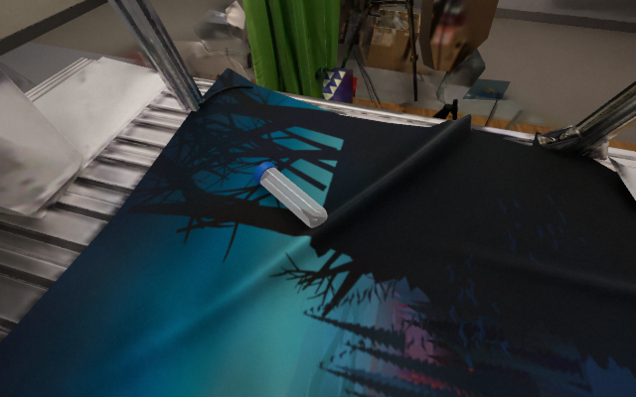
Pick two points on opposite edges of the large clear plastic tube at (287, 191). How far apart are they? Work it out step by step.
True span ≈ 9.6 cm
Opposite edges: (264, 171), (322, 223)
Apparent span = √((322 − 264)² + (223 − 171)²) = 78 px
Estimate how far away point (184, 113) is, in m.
0.368
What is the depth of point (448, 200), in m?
0.271
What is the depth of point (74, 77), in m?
0.398
